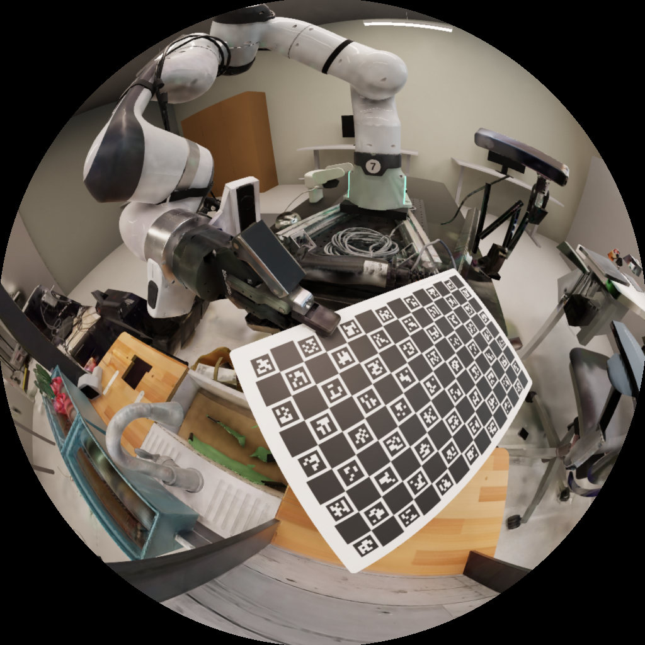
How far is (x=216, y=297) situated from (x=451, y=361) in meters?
0.250

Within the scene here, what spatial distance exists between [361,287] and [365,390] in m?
0.255

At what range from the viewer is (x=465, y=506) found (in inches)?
9.01

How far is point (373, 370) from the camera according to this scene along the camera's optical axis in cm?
17.5

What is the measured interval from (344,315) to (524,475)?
1.253 m

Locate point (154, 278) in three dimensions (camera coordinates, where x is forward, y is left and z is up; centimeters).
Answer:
(19.7, 18.8, 5.0)

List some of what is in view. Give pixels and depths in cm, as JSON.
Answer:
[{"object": "green towel", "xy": [251, 473], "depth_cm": 37.2}, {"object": "black cylinder", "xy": [346, 274], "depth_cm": 35.4}, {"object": "gray faucet", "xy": [128, 413], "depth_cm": 17.3}]

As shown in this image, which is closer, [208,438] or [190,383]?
[208,438]

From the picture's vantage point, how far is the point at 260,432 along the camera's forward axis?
1.452 ft

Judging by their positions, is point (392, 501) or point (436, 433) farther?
point (436, 433)

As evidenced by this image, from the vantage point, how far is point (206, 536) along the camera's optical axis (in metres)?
0.195

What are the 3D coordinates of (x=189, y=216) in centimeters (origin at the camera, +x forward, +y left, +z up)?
(19.2, 14.2, 11.3)

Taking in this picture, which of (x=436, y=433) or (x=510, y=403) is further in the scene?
(x=510, y=403)

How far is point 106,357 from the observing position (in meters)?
0.490

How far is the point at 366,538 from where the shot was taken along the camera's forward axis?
0.103m

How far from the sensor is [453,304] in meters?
0.234

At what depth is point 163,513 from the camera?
5.67 inches

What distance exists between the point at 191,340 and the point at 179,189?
129.5cm
